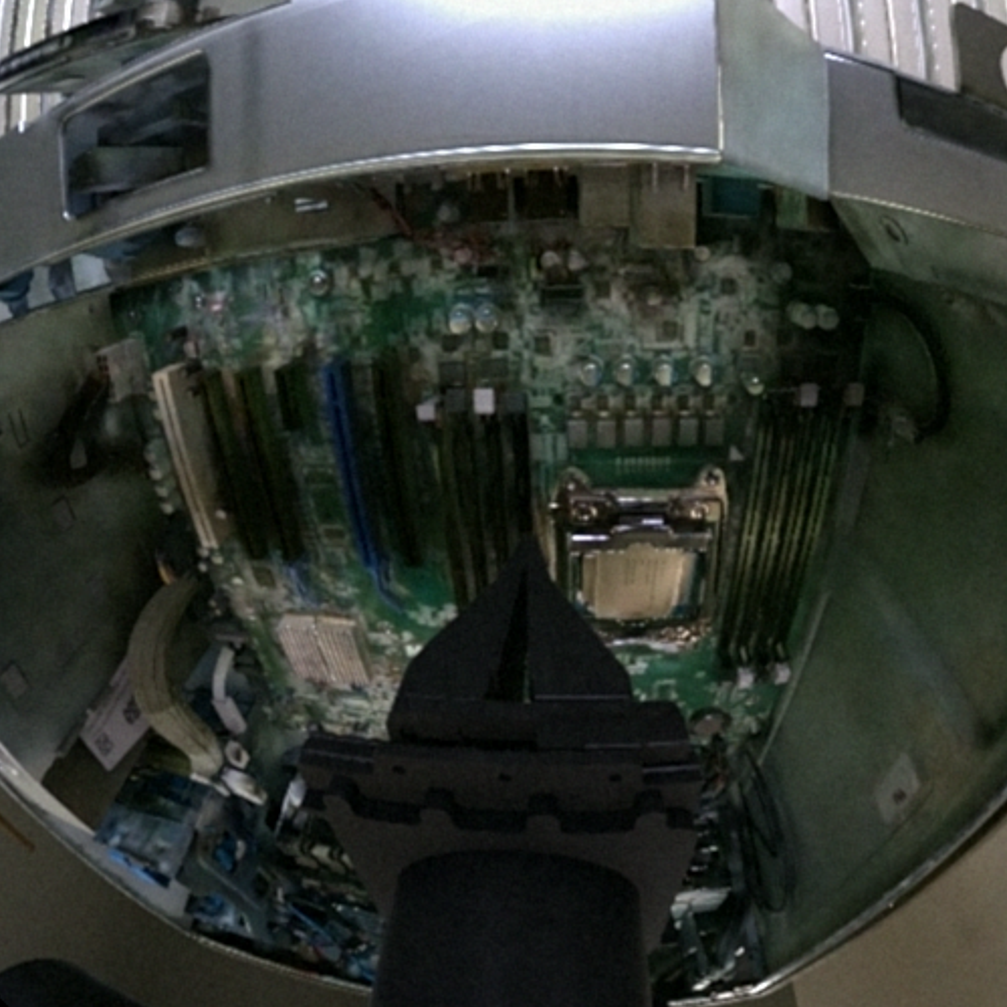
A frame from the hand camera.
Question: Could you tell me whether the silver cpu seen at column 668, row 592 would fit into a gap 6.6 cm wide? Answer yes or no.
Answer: yes

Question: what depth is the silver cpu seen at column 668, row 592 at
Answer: 0.228 m

